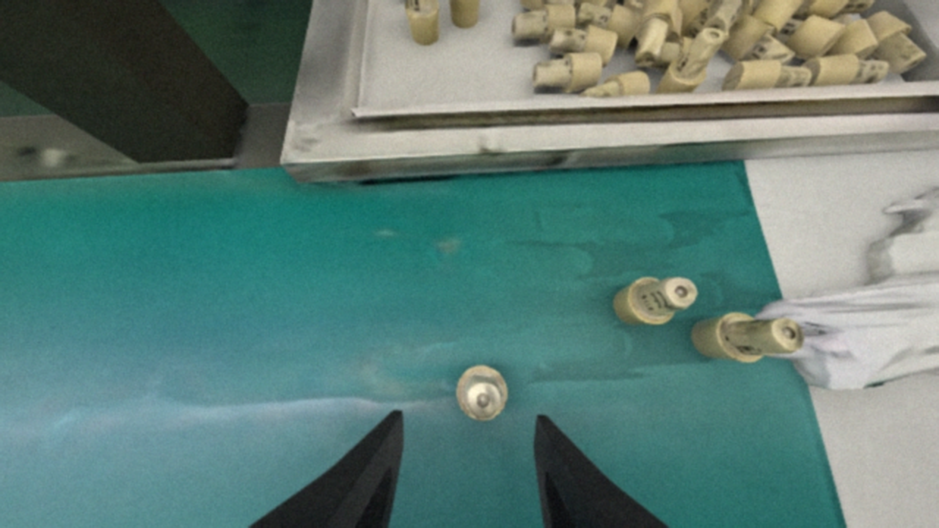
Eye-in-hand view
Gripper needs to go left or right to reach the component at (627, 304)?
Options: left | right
right
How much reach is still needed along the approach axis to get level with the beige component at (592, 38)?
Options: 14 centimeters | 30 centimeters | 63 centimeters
14 centimeters
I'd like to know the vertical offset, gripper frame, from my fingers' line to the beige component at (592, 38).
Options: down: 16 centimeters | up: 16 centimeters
up: 16 centimeters
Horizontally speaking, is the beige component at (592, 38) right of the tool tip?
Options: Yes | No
Yes
